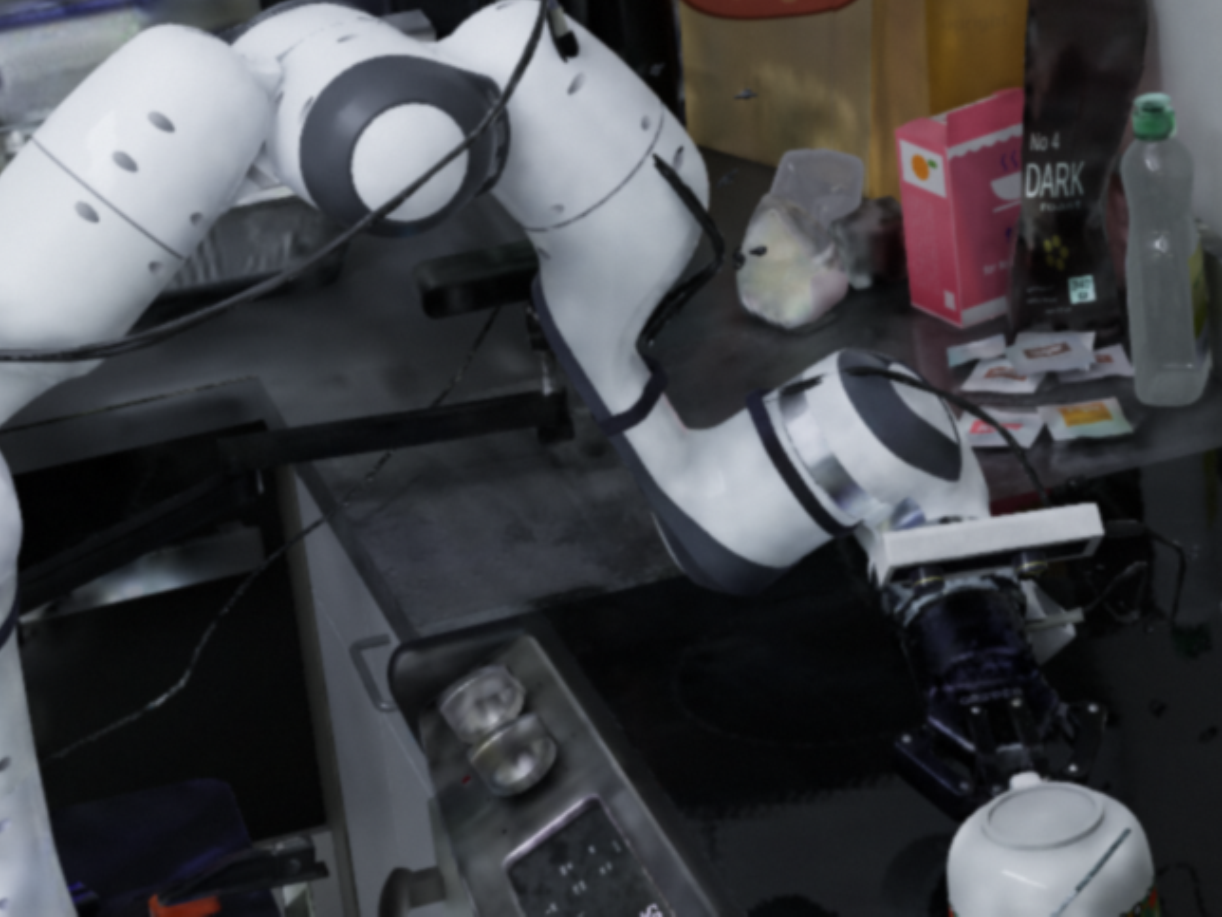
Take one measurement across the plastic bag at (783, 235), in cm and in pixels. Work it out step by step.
Physical size: about 7.0 cm
Opposite edges: (745, 230), (834, 243)
Size in the image = sqrt((834 - 745)^2 + (243 - 230)^2) = 90 px
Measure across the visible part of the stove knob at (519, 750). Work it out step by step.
Physical size: about 5.3 cm
Opposite edges: (482, 779), (549, 729)
Size in the image = sqrt((549 - 482)^2 + (779 - 729)^2) = 84 px
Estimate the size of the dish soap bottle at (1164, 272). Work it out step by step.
Physical size: about 19.7 cm
Opposite edges: (1155, 142), (1174, 406)
Size in the image = sqrt((1174 - 1155)^2 + (406 - 142)^2) = 265 px
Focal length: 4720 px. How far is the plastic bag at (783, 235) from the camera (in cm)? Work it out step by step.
Distance = focal length * physical size / size in the image = 4720 * 7.0 / 90 = 367.1 cm
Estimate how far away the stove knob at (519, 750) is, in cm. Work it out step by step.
Distance = focal length * physical size / size in the image = 4720 * 5.3 / 84 = 297.8 cm
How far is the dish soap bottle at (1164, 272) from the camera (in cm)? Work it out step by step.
Distance = focal length * physical size / size in the image = 4720 * 19.7 / 265 = 350.9 cm
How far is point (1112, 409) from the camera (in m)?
3.405
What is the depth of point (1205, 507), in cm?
324.8
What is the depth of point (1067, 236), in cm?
350.4
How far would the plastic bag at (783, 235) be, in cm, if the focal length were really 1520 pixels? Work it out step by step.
Distance = focal length * physical size / size in the image = 1520 * 7.0 / 90 = 118.2 cm
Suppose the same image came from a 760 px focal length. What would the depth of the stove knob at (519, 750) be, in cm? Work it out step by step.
Distance = focal length * physical size / size in the image = 760 * 5.3 / 84 = 48.0 cm
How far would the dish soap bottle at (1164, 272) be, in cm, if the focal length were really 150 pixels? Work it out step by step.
Distance = focal length * physical size / size in the image = 150 * 19.7 / 265 = 11.2 cm
